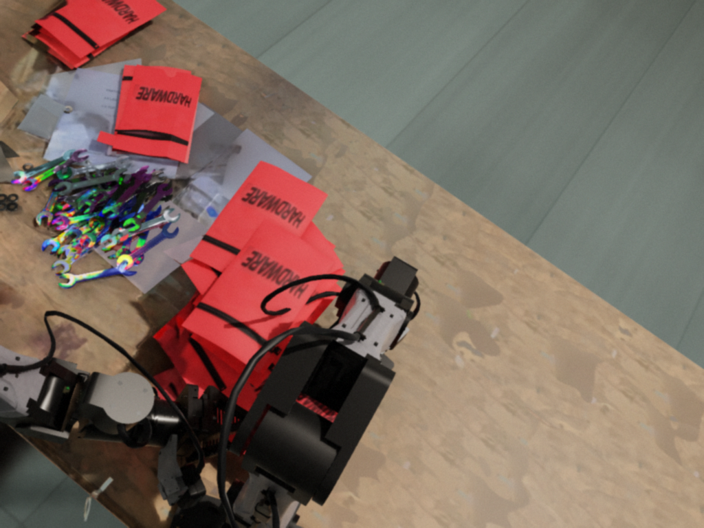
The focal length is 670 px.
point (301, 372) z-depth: 0.549m.
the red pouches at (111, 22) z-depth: 1.205m.
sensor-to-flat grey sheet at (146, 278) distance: 1.035m.
